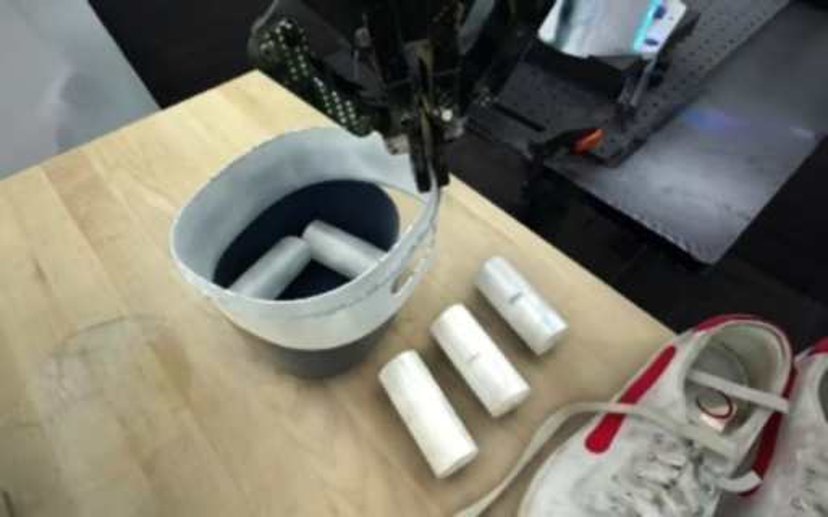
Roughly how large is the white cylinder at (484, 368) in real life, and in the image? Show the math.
Physical size ≈ 8.3 cm
Opposite edges: (441, 314), (515, 406)
Size in the image = √((515 − 441)² + (406 − 314)²) = 118 px
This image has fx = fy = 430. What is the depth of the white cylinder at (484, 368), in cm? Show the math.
Distance = focal length × physical size ÷ size in the image = 430 × 8.3 ÷ 118 = 30.2 cm
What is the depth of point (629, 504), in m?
0.238
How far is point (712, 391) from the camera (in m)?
0.304
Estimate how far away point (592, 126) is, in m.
0.496
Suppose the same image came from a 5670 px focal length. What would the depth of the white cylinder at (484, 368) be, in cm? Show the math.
Distance = focal length × physical size ÷ size in the image = 5670 × 8.3 ÷ 118 = 398.8 cm
